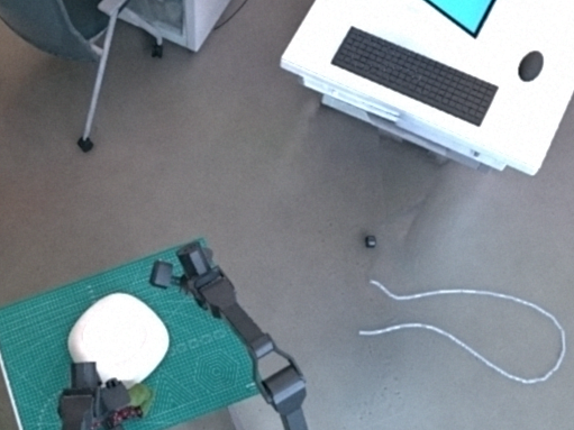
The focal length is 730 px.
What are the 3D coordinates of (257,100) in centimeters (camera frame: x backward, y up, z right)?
(-302.6, 46.0, -12.5)

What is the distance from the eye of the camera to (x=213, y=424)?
8.003 feet

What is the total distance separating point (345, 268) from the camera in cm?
274.2

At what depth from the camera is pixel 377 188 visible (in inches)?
114.25

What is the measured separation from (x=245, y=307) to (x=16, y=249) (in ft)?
2.926

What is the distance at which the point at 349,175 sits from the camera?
9.561ft

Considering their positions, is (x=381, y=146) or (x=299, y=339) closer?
(x=299, y=339)

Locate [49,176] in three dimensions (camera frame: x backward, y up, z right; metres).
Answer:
(-2.790, 0.153, -0.927)

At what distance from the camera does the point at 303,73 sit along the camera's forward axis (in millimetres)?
2172

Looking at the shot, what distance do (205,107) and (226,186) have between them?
1.218 ft

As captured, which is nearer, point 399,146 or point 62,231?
point 62,231

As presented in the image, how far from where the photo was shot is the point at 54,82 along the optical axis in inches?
117.24

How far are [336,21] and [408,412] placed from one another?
1.307m

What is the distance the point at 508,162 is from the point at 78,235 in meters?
1.520

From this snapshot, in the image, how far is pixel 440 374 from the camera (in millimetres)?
2602

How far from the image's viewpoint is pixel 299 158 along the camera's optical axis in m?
2.926

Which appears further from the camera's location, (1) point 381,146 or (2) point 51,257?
(1) point 381,146
